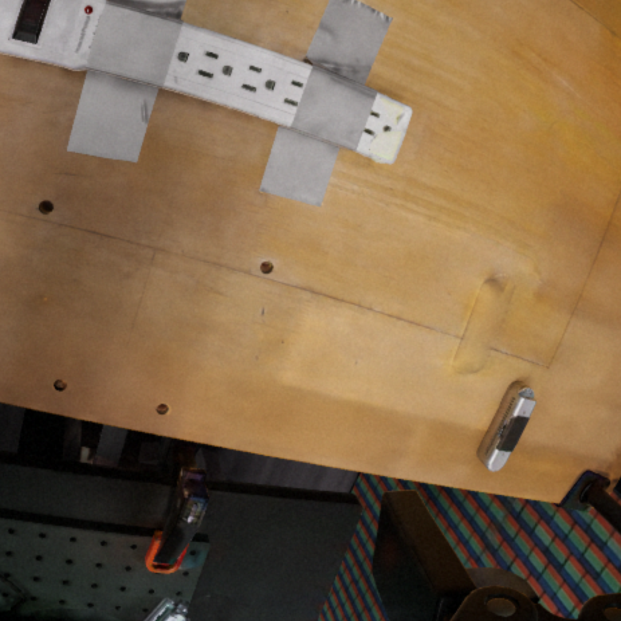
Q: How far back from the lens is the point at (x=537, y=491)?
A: ~62.2 cm.
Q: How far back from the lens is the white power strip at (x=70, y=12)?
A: ~31.1 cm.
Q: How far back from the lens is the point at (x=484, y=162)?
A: ~46.3 cm.
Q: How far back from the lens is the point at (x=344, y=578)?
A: ~139.8 cm.
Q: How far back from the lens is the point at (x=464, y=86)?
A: ~43.6 cm.
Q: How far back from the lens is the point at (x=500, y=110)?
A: ~45.2 cm.
